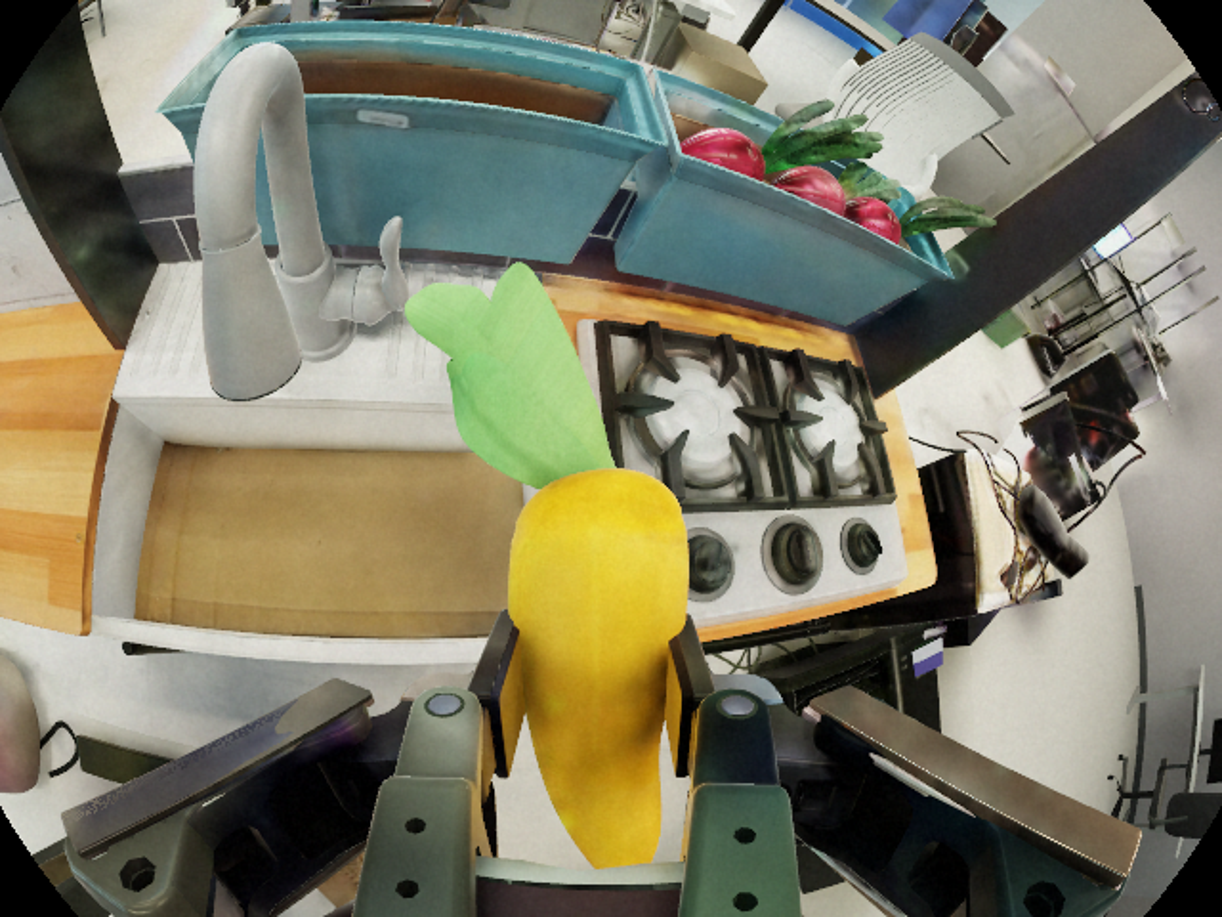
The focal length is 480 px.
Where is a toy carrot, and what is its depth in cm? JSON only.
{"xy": [592, 629], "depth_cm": 9.2}
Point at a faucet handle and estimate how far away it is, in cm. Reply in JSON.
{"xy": [369, 306], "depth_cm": 24.1}
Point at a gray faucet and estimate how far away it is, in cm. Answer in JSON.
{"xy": [256, 90], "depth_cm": 8.2}
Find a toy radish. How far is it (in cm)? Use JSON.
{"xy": [715, 149], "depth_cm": 23.5}
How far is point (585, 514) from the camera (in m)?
0.097
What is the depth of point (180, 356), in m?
0.235
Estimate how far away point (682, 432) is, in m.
0.313
